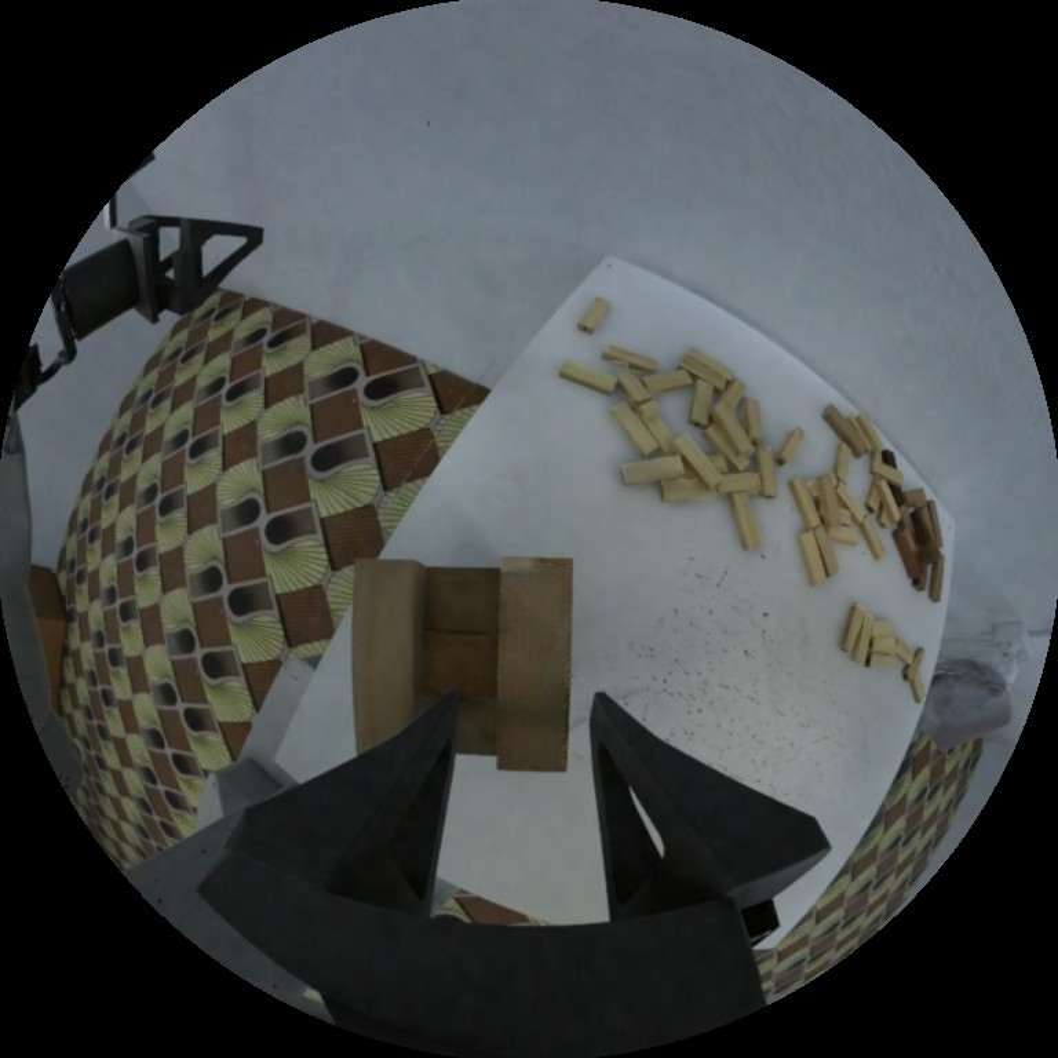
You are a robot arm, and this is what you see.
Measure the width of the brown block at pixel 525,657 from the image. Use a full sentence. From the image, the width of the brown block at pixel 525,657 is estimated at 22 mm.
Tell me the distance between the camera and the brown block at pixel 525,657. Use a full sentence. The estimated depth of the brown block at pixel 525,657 from the camera is 107 mm.
